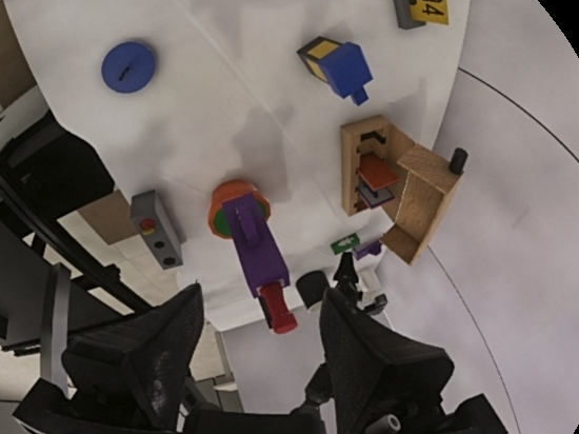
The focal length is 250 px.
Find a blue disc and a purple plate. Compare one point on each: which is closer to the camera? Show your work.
Blue disc: at (121, 67), depth ~ 18.0 cm
Purple plate: at (252, 240), depth ~ 21.8 cm
Compare the depths: 18.0 < 21.8
Answer: blue disc
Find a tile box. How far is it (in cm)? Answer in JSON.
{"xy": [436, 175], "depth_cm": 24.4}
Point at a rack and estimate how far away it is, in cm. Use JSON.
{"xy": [405, 7], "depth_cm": 17.6}
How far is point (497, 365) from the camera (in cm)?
33.4
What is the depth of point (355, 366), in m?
0.069
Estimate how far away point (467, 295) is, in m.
0.424
